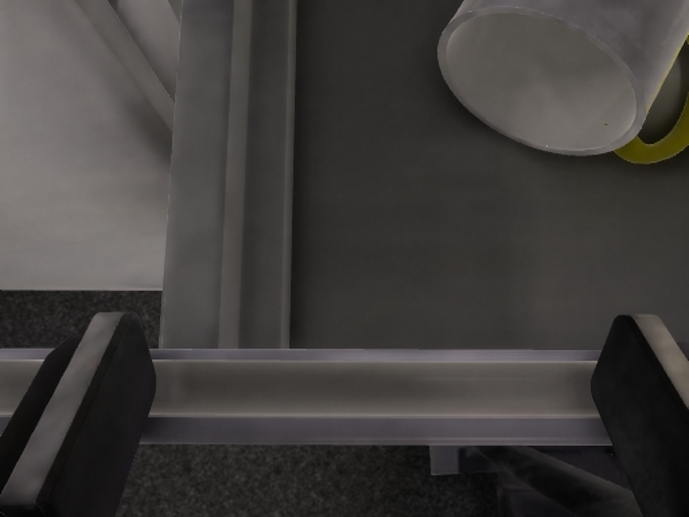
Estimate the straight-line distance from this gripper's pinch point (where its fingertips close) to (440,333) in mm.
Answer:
129

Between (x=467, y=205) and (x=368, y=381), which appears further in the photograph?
(x=467, y=205)

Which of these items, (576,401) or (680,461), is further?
(576,401)

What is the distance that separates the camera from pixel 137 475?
2.934 ft

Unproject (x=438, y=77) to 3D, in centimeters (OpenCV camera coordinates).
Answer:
(4.4, -8.4, 26.2)

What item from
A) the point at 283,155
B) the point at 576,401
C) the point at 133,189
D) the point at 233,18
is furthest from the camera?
the point at 133,189

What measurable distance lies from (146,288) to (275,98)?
646 mm

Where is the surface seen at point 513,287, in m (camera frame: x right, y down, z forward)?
(0.073, 0.012, 0.243)

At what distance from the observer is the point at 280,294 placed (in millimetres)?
221

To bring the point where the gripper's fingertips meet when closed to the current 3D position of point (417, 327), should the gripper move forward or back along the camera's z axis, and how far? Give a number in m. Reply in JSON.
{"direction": "forward", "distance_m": 0.123}

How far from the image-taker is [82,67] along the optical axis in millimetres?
221

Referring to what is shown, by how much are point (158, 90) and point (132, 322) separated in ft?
0.632

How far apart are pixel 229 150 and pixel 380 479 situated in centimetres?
81.0

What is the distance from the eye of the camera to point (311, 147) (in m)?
0.255

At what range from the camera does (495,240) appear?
0.247 meters

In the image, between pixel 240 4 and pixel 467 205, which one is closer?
pixel 240 4

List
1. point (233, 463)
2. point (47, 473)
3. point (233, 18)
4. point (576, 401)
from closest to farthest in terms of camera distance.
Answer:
point (47, 473)
point (576, 401)
point (233, 18)
point (233, 463)

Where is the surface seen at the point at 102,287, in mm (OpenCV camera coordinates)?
(-344, 41, 802)

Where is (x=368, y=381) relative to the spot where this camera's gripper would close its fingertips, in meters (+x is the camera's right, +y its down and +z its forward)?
(-0.001, 0.017, 0.000)

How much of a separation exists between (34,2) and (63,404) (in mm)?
155

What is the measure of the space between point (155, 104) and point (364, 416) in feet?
0.666

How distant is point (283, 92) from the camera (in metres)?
0.236

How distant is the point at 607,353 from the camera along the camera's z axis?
4.08 inches

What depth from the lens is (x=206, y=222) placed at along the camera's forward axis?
0.579 feet

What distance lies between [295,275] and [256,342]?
0.143 ft

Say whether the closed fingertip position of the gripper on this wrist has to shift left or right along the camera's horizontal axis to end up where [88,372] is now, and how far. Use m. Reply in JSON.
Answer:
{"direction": "left", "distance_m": 0.045}

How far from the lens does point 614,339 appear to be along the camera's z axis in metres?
0.101
